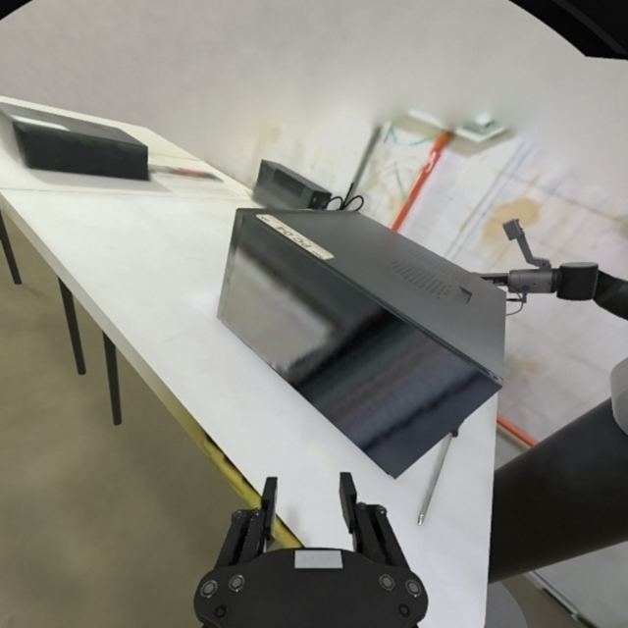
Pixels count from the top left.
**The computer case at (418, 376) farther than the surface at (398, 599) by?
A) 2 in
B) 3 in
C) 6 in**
C

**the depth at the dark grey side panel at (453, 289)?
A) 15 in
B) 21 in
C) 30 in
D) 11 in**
A

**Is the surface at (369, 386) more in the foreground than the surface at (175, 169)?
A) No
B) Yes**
B

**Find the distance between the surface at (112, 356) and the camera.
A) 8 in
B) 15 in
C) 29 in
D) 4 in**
C

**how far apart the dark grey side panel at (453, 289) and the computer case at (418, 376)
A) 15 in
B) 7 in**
B

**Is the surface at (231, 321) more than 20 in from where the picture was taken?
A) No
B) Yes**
A

